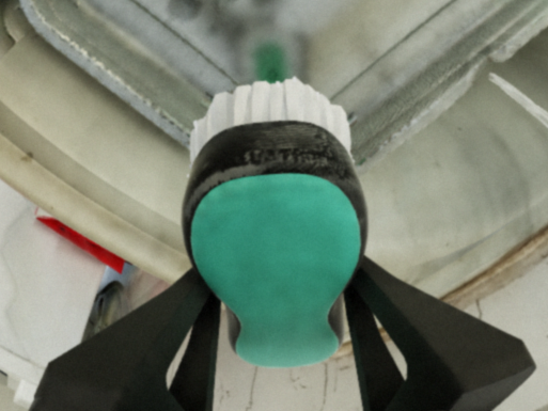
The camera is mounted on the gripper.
How distant is pixel (375,59) from pixel (362,273) (cm)? Roughly is fine. Leave out the unit.
=> 14
In the actual world, pixel (98,84) is how far from pixel (288,18) (cm)? Roughly is fine. Leave out the unit.
=> 12
Is pixel (457,16) further away from the camera than pixel (332,288)? (Y/N)
=> Y
Pixel (98,84) closer than pixel (362,273)? (Y/N)
=> N
If I drew a straight line from pixel (457,16) to pixel (229,280), how long would it be (cm)? Roughly is fine. Leave out the unit.
=> 20
